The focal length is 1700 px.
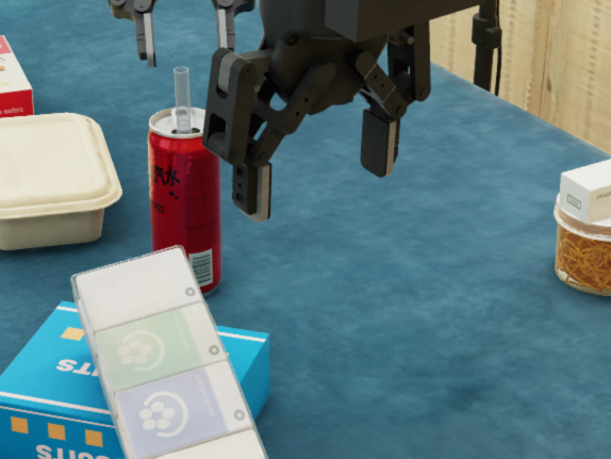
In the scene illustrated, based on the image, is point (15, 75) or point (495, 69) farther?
point (495, 69)

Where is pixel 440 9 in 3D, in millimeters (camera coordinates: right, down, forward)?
(69, -113, 877)

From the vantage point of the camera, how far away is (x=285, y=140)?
5.418ft

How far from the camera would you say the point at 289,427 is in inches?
47.96

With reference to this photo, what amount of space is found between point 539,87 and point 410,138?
98.0cm

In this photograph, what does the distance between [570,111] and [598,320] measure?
4.058ft

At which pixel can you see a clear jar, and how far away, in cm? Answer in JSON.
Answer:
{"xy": [604, 277], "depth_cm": 138.0}

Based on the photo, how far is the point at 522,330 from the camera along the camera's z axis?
1340mm

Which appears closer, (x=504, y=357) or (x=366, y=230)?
(x=504, y=357)

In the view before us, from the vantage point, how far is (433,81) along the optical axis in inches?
70.24

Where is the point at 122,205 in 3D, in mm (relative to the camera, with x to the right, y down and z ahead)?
(-164, -22, 1525)

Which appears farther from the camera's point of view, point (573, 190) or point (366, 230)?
point (366, 230)

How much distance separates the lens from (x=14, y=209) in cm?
141.1

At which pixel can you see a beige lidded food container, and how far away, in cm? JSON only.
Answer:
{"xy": [92, 222], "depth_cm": 144.7}

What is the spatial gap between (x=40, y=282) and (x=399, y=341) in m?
0.304

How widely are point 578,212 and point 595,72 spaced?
116.1 cm

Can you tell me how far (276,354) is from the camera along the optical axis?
1.305 metres

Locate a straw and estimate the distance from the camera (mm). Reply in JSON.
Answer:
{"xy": [179, 72], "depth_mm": 1285}

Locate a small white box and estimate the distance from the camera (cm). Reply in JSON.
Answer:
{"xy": [578, 185], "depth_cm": 135.5}

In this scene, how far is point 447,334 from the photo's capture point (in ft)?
4.373

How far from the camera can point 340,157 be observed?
63.72 inches
